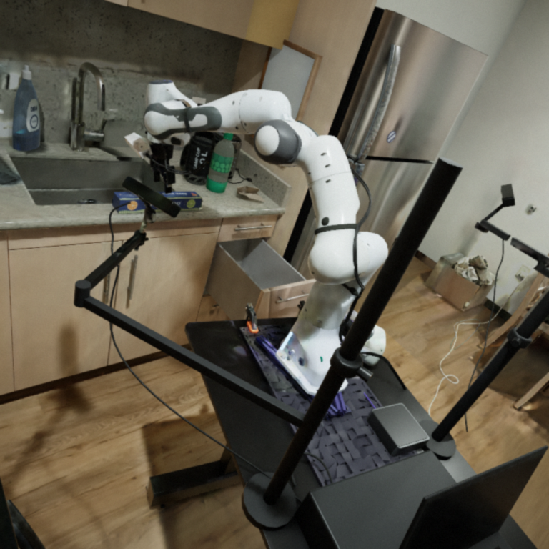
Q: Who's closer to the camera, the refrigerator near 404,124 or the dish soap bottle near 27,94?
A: The dish soap bottle
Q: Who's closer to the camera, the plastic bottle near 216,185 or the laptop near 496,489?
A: The laptop
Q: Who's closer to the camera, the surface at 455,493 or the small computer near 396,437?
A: The surface at 455,493
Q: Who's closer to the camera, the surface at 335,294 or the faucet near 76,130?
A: The surface at 335,294
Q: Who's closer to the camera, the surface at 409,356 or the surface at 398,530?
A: The surface at 398,530
